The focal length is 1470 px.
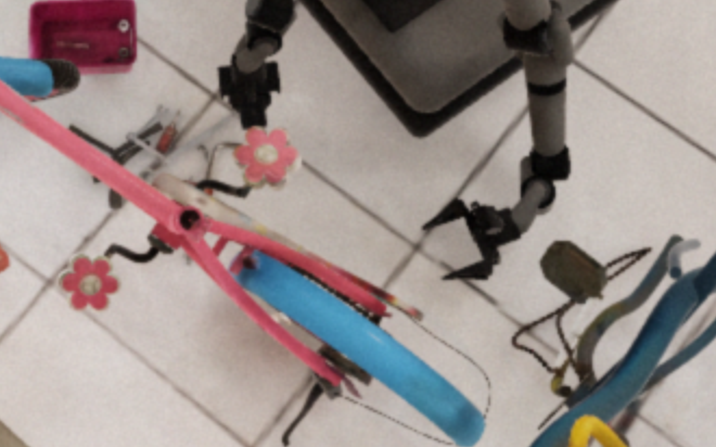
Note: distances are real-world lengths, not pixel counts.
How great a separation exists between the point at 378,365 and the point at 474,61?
66.1cm

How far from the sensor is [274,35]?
7.743ft

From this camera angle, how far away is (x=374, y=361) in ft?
6.600

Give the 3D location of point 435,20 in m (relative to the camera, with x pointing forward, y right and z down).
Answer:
(2.471, 0.128, -0.339)

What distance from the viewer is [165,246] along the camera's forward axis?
2257 mm

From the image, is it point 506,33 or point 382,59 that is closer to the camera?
point 506,33

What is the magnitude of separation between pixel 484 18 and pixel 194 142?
1.796 feet

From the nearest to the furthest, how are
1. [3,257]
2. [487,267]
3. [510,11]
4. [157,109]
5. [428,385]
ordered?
[3,257] → [428,385] → [510,11] → [487,267] → [157,109]

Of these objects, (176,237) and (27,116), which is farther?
(176,237)

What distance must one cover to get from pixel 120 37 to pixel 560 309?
914 mm

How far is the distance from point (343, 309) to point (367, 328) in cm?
4.2

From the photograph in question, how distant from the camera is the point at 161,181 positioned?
2.230 m

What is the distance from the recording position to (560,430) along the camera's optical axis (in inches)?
73.54

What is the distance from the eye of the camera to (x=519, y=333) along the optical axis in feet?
8.147

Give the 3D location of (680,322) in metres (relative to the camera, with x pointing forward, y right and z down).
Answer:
(2.076, 0.442, 0.135)

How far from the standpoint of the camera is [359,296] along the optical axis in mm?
2208

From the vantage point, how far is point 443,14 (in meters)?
2.475

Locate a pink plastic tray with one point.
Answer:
(90, 18)
